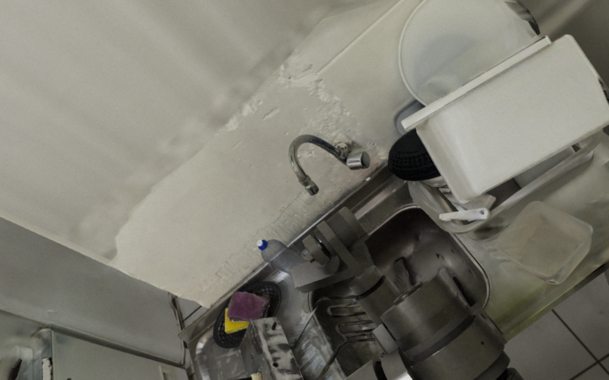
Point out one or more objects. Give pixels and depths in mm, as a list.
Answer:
- translucent plastic box (547, 256): 1076 mm
- black oval basket (273, 306): 1421 mm
- clear bottle (286, 258): 1290 mm
- metal tap (339, 148): 1272 mm

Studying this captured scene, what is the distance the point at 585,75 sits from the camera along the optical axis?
897mm

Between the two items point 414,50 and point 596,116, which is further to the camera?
point 414,50

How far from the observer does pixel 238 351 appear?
1.349 m

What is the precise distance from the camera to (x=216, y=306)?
1.484 metres

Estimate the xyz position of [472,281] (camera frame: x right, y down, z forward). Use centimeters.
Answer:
(41.2, 22.4, 127.4)

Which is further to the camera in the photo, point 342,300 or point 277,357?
point 342,300

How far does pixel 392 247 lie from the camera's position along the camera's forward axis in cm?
141.8

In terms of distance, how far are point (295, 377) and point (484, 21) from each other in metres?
0.888

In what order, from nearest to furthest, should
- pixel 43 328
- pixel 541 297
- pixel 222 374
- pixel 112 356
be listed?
pixel 541 297 → pixel 222 374 → pixel 43 328 → pixel 112 356

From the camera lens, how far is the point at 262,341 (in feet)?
4.084

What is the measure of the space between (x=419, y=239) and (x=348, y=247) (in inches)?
21.06

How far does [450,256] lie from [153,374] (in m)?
1.586

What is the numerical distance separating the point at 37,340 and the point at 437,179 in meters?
1.701

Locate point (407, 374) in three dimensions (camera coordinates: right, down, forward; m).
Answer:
(0.108, 0.194, 0.544)

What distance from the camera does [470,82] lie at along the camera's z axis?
942mm

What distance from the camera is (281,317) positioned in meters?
1.389

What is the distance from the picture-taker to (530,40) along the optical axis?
1.093m
